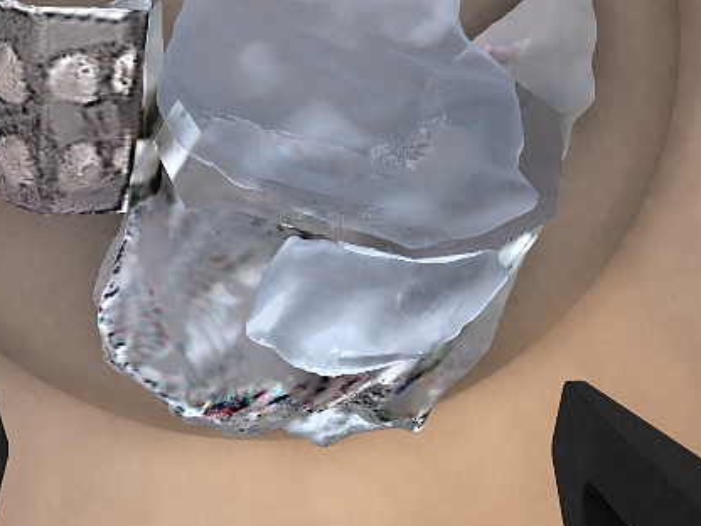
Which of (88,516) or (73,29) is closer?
(73,29)

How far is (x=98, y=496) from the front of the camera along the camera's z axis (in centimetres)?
21.8

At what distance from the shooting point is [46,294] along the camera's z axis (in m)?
0.22

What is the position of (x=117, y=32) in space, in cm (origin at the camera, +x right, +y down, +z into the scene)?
(-4.5, -4.4, 15.6)

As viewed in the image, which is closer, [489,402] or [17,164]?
[17,164]

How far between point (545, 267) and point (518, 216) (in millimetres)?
83

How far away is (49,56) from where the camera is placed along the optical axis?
0.15 m

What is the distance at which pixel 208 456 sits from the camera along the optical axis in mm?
245

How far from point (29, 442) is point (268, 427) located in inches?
2.75

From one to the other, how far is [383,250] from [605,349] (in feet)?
0.32

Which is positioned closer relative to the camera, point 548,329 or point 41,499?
point 41,499

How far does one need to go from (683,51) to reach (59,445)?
19.1 cm

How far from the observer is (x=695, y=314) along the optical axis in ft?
0.65

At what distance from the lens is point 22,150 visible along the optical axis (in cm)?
16.1

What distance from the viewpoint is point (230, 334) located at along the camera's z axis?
0.18 meters

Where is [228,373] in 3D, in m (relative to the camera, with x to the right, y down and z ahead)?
(-0.028, 0.025, 0.183)

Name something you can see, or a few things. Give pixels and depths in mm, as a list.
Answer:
- crumpled translucent wrapper (364, 61): 160 mm
- silver pill blister pack (54, 135): 160 mm

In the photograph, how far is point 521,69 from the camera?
178 mm
